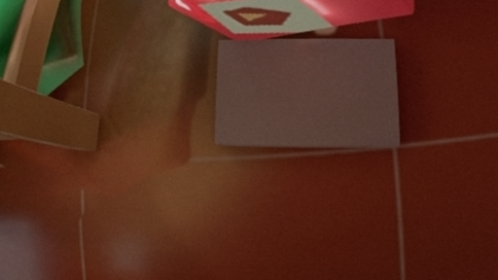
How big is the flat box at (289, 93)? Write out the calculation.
Real size ≈ 14.9 cm
Opposite edges: (215, 93), (397, 93)
Size in pixels = 397 − 215 = 182 px
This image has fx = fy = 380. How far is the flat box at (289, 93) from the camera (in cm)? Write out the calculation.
Depth = focal length × real size ÷ size in pixels = 380 × 14.9 ÷ 182 = 31.1 cm
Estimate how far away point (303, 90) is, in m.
0.302
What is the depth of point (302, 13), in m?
0.263
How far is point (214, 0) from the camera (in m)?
0.252
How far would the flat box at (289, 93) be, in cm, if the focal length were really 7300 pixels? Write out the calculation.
Depth = focal length × real size ÷ size in pixels = 7300 × 14.9 ÷ 182 = 597.6 cm
